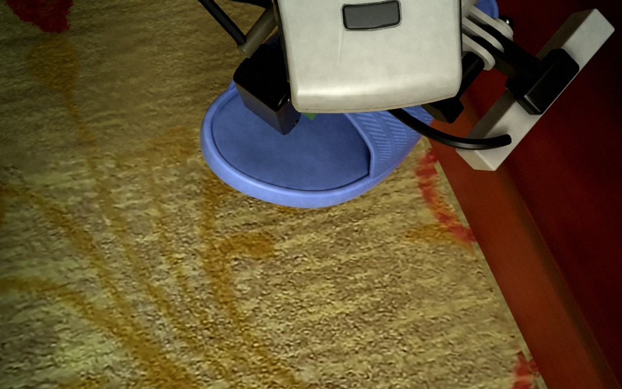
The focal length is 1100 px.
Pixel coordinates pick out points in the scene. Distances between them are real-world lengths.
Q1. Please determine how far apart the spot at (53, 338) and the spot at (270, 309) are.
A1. 145 mm

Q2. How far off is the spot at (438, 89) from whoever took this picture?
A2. 403 mm

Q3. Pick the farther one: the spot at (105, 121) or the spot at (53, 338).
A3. The spot at (105, 121)

